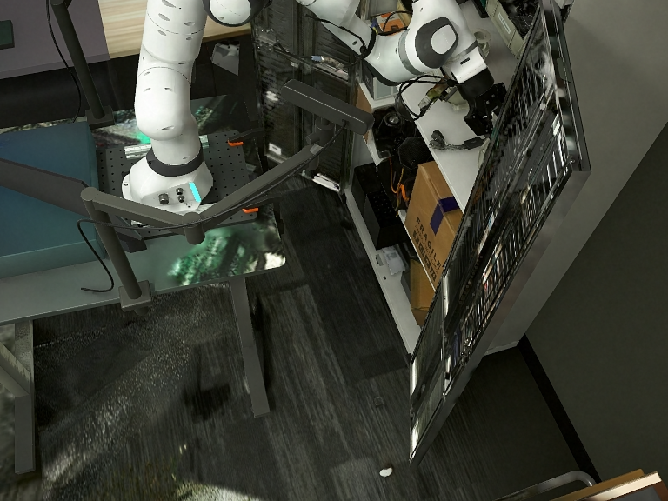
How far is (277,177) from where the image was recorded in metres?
1.193

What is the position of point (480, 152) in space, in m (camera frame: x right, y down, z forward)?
(0.391, -0.261, 1.731)

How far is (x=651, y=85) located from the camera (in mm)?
1346

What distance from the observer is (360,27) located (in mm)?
1292

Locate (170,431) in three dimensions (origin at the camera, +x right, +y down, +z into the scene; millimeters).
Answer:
(-615, 680, 2432)

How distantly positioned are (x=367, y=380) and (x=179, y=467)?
777 millimetres

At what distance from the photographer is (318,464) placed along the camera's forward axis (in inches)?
94.07

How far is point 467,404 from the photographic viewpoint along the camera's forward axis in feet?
8.328

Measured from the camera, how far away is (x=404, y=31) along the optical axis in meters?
1.285

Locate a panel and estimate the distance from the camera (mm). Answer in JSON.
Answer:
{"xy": [488, 281], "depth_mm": 1356}

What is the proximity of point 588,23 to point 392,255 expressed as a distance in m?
1.601

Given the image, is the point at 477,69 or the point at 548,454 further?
the point at 548,454

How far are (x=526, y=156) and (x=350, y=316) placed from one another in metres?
1.673

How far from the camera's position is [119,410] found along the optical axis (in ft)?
8.097

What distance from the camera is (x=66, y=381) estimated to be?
252.0cm

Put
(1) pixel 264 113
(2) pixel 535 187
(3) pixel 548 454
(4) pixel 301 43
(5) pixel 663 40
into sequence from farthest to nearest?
1. (1) pixel 264 113
2. (3) pixel 548 454
3. (4) pixel 301 43
4. (5) pixel 663 40
5. (2) pixel 535 187

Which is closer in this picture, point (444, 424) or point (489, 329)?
point (489, 329)

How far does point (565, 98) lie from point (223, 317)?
1976 millimetres
